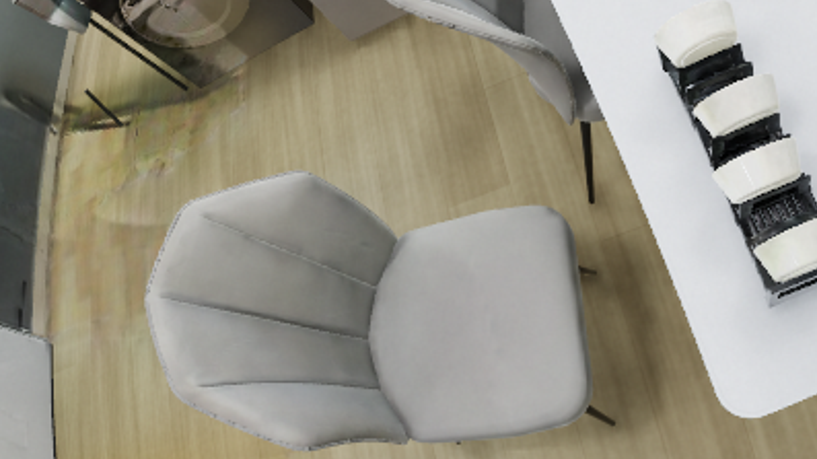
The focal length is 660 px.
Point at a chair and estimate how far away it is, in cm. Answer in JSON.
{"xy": [315, 301], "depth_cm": 116.4}
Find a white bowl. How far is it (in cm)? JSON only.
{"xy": [807, 256], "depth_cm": 67.4}
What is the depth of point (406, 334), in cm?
123.6
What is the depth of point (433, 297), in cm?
123.9
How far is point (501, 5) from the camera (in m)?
1.301
